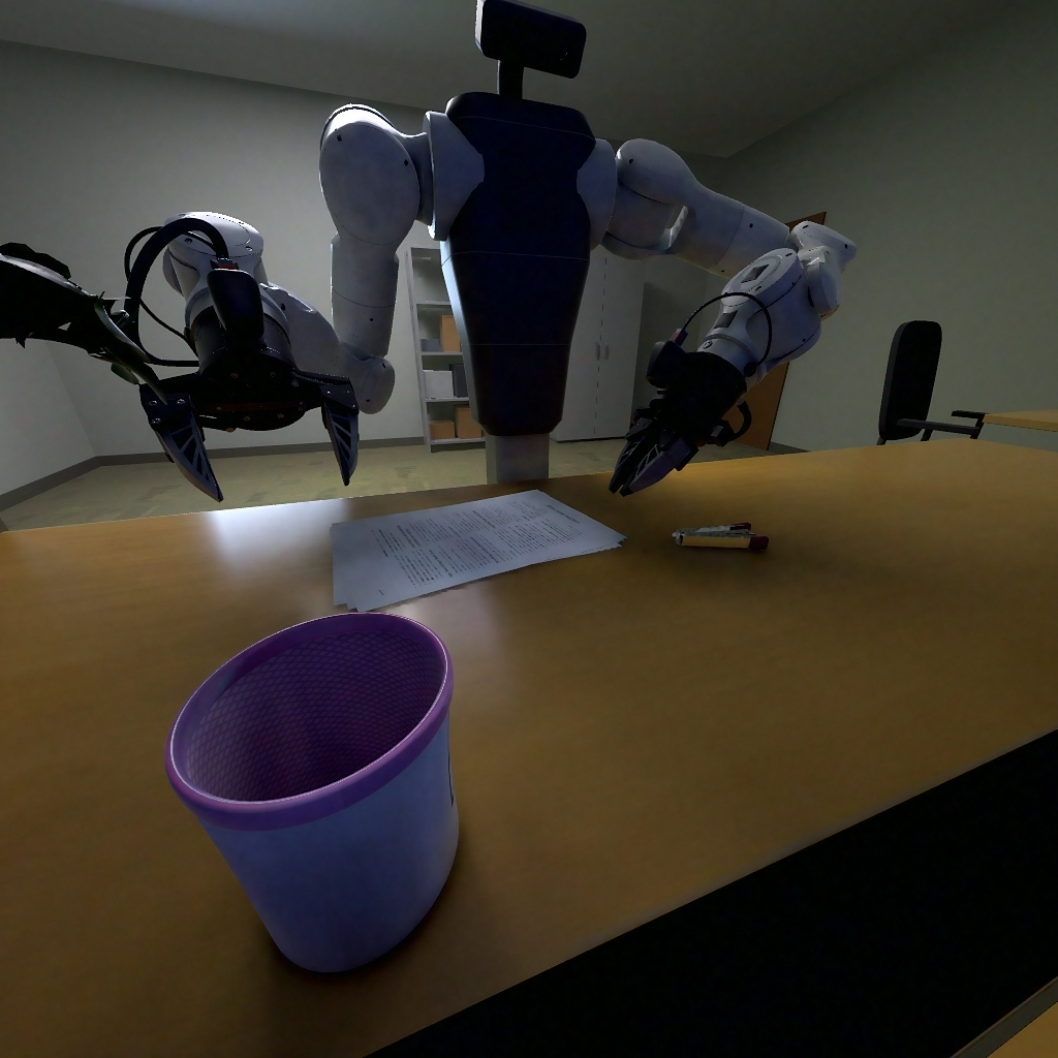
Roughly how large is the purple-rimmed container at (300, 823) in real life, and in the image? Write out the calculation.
Actual size ≈ 12.4 cm
Edges: (257, 641), (434, 904)
Apparent size = √((434 - 257)² + (904 - 641)²) = 317 px
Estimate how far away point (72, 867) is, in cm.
17.6
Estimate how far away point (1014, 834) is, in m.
0.191
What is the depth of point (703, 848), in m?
0.183
